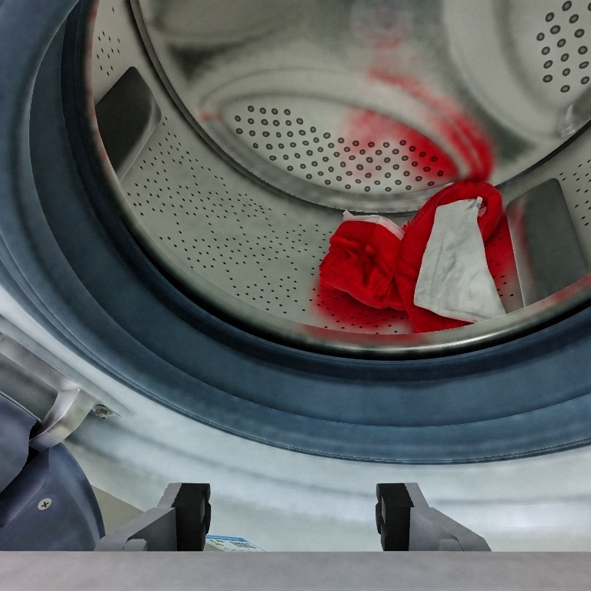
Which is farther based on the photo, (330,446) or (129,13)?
(129,13)

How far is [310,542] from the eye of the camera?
1.475 ft

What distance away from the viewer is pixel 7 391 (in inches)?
11.22

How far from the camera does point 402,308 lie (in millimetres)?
499

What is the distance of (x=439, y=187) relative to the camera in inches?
22.92

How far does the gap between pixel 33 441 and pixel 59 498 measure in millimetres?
38

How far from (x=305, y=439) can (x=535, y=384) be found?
151 millimetres

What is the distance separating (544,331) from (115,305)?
0.275 meters

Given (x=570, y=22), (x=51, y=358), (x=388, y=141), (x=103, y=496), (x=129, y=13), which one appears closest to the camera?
(x=51, y=358)

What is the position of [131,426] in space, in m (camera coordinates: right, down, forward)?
(-0.121, 0.097, 0.331)

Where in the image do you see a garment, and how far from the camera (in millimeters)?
(443, 265), 450 millimeters

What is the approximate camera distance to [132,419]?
32.0 cm

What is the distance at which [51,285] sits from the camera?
7.93 inches

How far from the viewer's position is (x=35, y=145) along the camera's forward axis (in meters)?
0.197

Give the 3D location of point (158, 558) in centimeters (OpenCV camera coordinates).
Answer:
(-3.4, 6.6, 11.3)

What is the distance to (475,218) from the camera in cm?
45.4

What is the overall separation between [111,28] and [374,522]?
509mm

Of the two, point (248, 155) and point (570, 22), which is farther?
point (248, 155)
